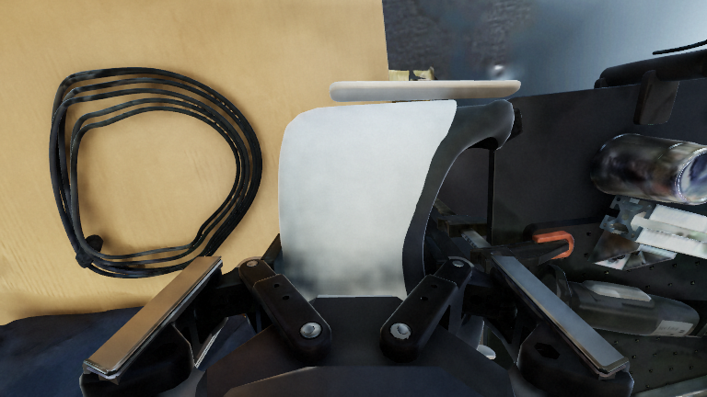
The shiny metallic cylinder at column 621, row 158 is located 27.8cm from the end effector's fingertips.
